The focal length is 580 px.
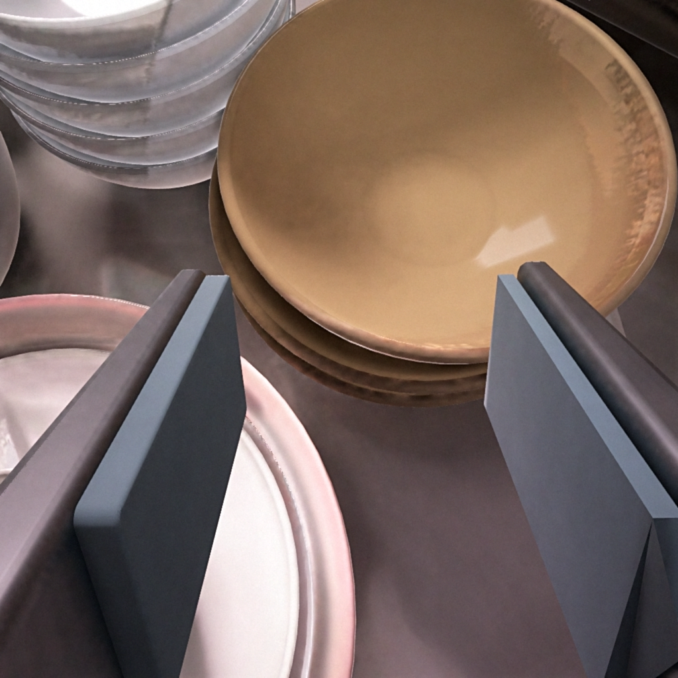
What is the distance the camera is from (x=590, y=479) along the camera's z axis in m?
0.046

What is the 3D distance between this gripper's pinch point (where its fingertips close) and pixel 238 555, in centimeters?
11.1

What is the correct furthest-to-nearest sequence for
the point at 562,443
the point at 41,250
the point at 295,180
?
1. the point at 41,250
2. the point at 295,180
3. the point at 562,443

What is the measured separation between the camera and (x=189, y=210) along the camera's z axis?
0.861ft

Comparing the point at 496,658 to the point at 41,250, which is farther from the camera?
the point at 41,250

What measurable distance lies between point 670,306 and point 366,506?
64.3cm

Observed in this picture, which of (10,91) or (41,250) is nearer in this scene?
(10,91)

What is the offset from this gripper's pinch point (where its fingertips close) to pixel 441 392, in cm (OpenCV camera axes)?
(2.6, 1.4, 8.4)

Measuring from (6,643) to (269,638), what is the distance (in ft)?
0.468

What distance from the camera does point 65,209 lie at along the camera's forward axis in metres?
0.263

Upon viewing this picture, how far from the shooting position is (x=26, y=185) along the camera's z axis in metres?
0.267

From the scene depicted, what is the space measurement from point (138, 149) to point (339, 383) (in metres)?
0.105

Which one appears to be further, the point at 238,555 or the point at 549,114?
the point at 549,114

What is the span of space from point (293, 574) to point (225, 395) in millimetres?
105

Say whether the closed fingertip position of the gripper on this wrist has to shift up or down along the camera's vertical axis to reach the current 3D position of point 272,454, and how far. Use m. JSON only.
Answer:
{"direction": "down", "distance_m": 0.032}

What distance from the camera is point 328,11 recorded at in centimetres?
18.7

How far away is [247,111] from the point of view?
7.03 inches

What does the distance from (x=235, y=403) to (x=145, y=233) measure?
20.4 centimetres

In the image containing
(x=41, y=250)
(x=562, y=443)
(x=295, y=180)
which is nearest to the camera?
(x=562, y=443)

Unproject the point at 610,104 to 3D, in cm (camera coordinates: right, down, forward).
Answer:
(8.6, -7.5, 18.4)

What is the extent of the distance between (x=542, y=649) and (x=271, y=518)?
0.116 m

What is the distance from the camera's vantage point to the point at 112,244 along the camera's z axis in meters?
0.257

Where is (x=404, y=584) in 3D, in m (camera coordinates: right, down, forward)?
(0.024, 0.090, 0.212)

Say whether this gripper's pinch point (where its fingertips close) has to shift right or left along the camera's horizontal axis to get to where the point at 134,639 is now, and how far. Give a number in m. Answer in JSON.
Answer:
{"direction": "left", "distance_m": 0.019}

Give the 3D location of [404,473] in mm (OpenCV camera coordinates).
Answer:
(26, 52, 225)

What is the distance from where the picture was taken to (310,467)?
0.519 feet

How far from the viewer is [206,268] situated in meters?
0.253
